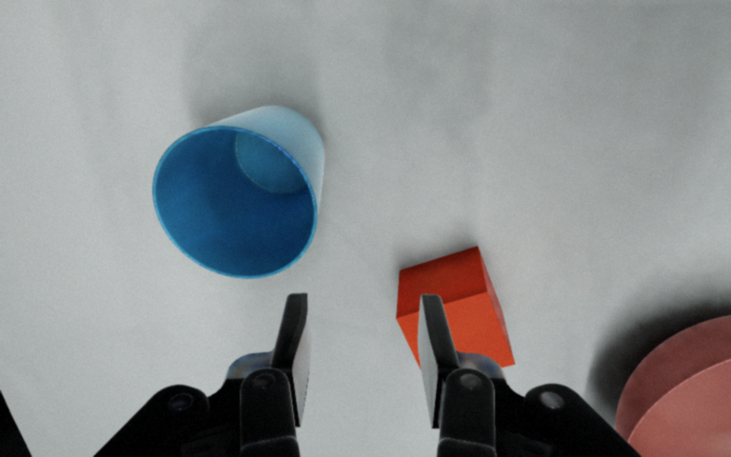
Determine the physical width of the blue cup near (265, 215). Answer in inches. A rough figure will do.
3 in.

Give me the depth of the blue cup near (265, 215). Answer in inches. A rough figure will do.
12 in.

